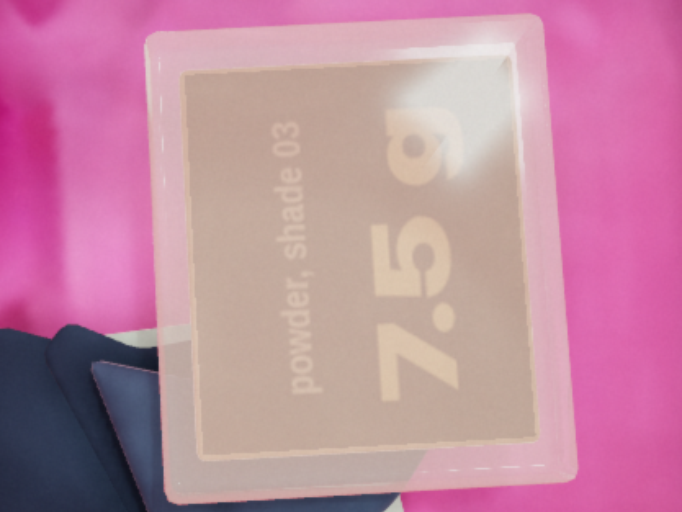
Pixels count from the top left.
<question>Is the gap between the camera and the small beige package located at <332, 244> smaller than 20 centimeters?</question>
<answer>Yes.</answer>
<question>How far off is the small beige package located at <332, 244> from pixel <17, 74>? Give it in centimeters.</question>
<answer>6.4 centimeters.</answer>
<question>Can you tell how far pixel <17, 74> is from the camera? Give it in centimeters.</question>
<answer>16.0 centimeters.</answer>
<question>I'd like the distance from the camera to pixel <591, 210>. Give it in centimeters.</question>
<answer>16.8 centimeters.</answer>
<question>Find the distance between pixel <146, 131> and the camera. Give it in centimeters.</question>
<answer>16.2 centimeters.</answer>
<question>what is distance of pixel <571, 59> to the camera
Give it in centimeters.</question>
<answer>16.4 centimeters.</answer>
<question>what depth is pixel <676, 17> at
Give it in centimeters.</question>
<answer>16.3 centimeters.</answer>
